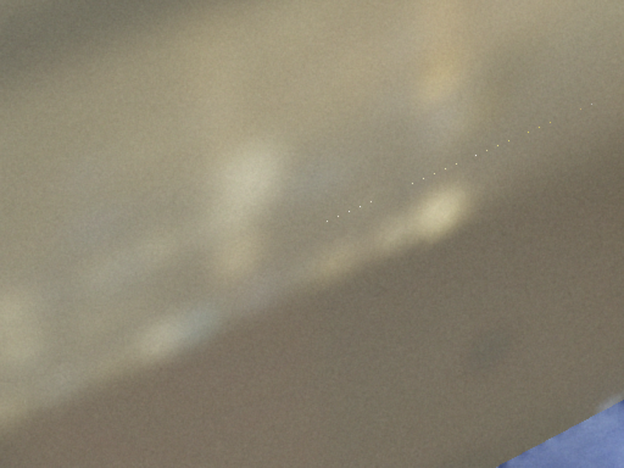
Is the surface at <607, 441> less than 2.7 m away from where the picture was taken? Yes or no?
No
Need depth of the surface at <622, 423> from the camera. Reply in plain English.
From the look of it, the surface at <622, 423> is 3.40 m from the camera.
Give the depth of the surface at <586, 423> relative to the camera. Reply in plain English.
The camera is separated from the surface at <586, 423> by 3.41 m.
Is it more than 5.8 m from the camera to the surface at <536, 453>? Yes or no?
No
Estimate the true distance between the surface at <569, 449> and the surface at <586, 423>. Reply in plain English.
The 3D distance between the surface at <569, 449> and the surface at <586, 423> comes to 0.09 m.
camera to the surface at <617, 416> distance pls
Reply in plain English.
The surface at <617, 416> appears at a camera distance of 3.42 m.
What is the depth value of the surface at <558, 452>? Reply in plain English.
The distance from the camera to the surface at <558, 452> is 3.36 m.
